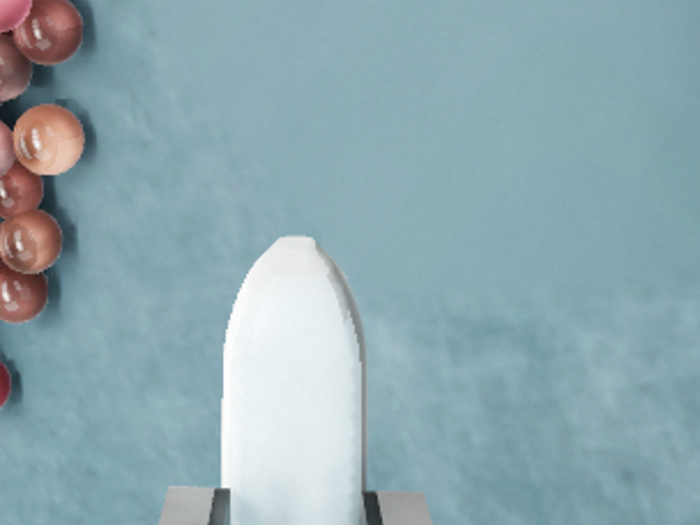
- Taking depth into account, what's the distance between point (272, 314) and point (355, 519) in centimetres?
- 2.8 centimeters
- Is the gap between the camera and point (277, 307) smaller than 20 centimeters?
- Yep
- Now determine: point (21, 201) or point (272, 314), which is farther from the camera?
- Point (21, 201)
